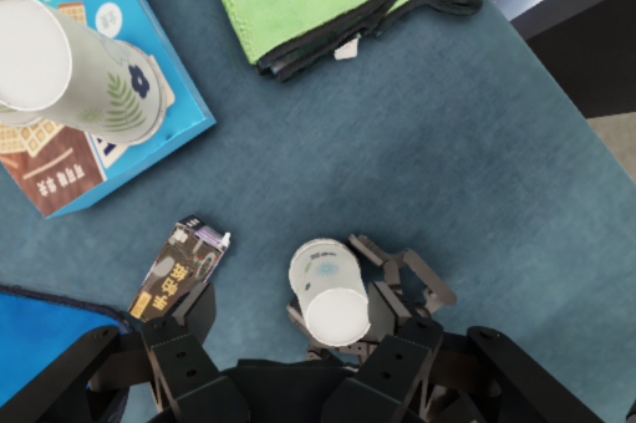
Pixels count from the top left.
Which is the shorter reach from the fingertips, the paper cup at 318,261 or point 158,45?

paper cup at 318,261

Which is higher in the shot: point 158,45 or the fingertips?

Point 158,45.

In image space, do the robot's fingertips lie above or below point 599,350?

Above.

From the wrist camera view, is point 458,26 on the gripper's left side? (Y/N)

N.

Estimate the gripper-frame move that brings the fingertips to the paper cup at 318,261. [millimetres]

right: 22, then down: 11, then forward: 88

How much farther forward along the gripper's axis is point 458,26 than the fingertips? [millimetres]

135

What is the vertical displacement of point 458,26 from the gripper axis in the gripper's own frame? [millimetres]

up: 184

